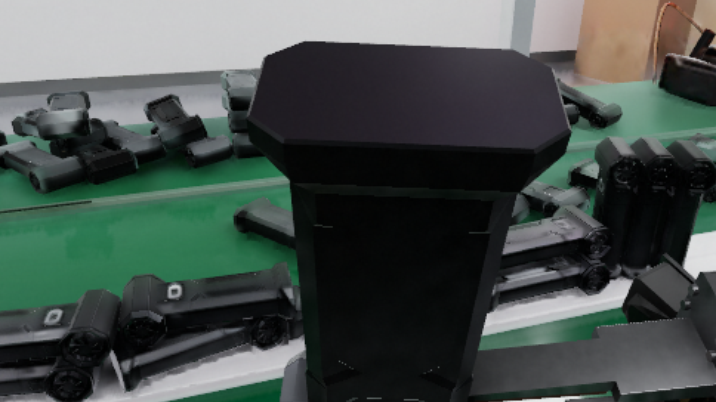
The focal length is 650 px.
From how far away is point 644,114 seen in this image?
1319mm

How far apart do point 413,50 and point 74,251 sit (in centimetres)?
79.1

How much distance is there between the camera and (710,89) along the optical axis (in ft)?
4.44

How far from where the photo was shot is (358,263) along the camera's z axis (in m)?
0.15

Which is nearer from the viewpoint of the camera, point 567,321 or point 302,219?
point 302,219

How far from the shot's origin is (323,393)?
0.19 meters

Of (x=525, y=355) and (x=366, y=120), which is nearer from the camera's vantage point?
(x=366, y=120)

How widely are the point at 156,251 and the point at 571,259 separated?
0.51 meters

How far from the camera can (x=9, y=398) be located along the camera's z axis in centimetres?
57.4

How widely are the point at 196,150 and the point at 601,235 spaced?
0.62 meters

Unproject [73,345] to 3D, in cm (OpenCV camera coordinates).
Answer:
(-23.7, 12.0, 54.5)

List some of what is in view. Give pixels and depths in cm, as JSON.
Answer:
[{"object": "dark grey appliance", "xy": [170, 130], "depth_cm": 102.2}]

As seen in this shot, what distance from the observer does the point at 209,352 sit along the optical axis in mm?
607

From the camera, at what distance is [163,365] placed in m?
0.59

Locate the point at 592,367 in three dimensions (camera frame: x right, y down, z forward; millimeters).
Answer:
(76, 54, 207)

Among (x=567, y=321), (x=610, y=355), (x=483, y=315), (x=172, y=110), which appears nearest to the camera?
(x=483, y=315)

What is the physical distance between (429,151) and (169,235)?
80.1cm

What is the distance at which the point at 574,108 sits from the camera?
123.2 centimetres
